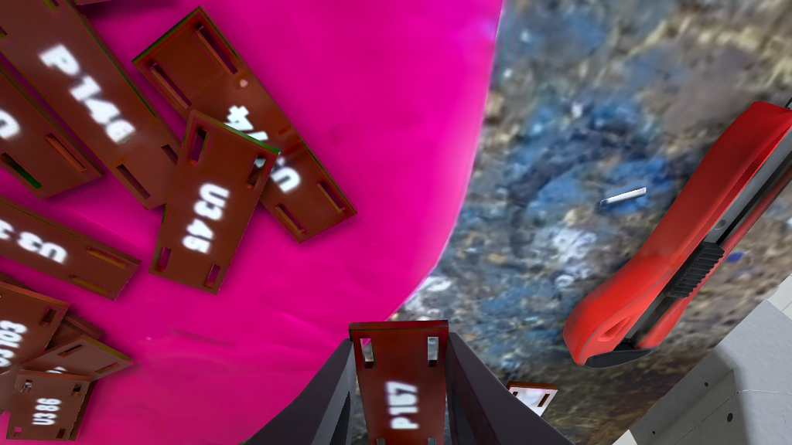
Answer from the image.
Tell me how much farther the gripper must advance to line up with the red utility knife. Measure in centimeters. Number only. 3.8
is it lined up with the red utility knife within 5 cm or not no
